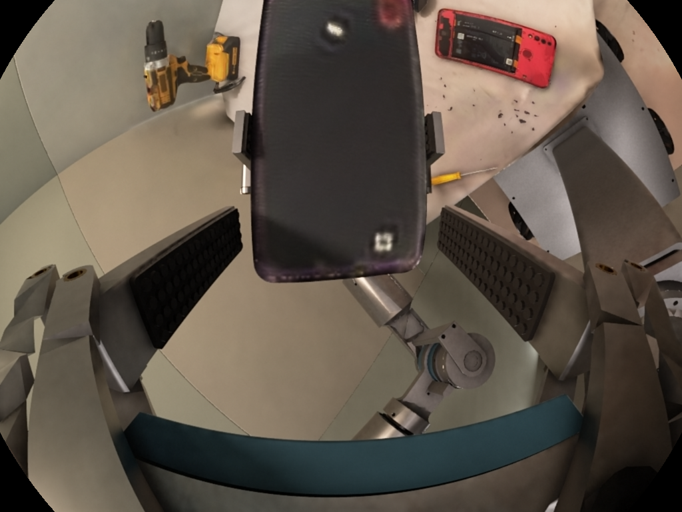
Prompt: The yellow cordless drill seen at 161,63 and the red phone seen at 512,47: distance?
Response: 23.5 in

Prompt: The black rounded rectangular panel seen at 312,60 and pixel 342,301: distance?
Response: 21.2 in

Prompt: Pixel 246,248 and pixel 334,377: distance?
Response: 13.1 in

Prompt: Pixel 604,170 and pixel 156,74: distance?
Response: 33.2 in

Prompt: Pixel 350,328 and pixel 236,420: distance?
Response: 12.5 in

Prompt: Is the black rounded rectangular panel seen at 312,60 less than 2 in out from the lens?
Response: no

